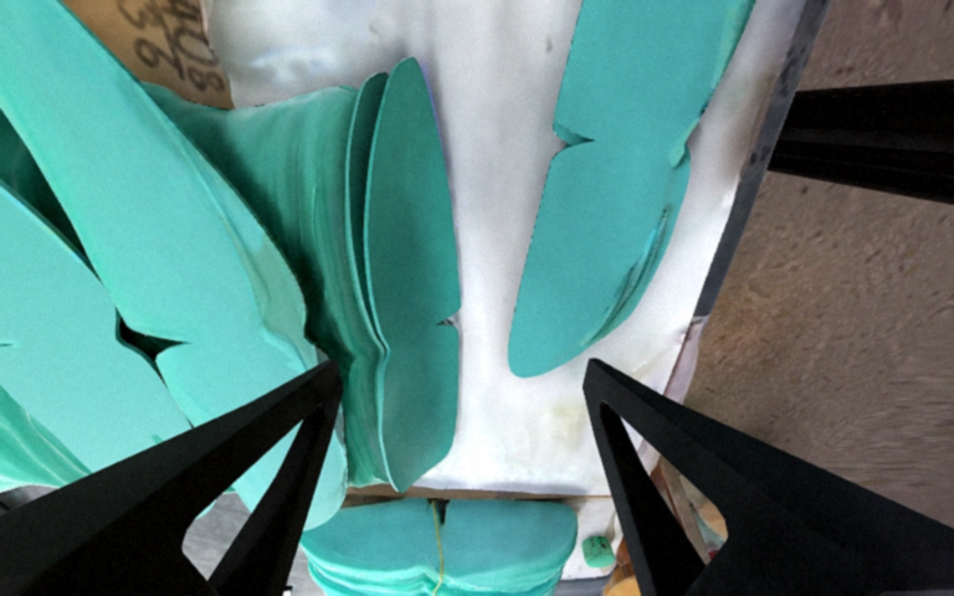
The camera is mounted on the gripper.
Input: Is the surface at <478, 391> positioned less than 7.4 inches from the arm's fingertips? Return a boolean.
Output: true
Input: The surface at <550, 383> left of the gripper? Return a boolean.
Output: false
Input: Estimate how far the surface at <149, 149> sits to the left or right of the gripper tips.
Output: left by 4.0 inches
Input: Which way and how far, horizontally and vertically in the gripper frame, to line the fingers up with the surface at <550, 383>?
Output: right by 2.3 inches, then down by 3.3 inches
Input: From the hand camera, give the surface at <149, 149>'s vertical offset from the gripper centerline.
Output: up by 2.7 inches
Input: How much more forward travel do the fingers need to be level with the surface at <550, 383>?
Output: roughly 3.2 inches
